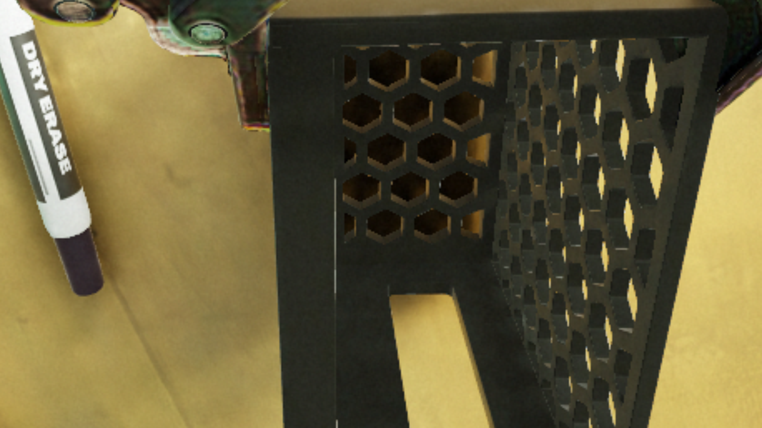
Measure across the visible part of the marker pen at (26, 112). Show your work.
Actual size: about 1.7 cm
Endpoints: (9, 118), (56, 102)
Size in pixels = sqrt((56 - 9)^2 + (118 - 102)^2) = 50 px
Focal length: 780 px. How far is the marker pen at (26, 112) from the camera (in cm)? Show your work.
Depth = focal length * actual size / size in pixels = 780 * 1.7 / 50 = 26.5 cm
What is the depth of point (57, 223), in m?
0.289
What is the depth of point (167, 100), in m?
0.287
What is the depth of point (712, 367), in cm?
33.5
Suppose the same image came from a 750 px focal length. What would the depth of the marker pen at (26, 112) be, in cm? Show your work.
Depth = focal length * actual size / size in pixels = 750 * 1.7 / 50 = 25.5 cm
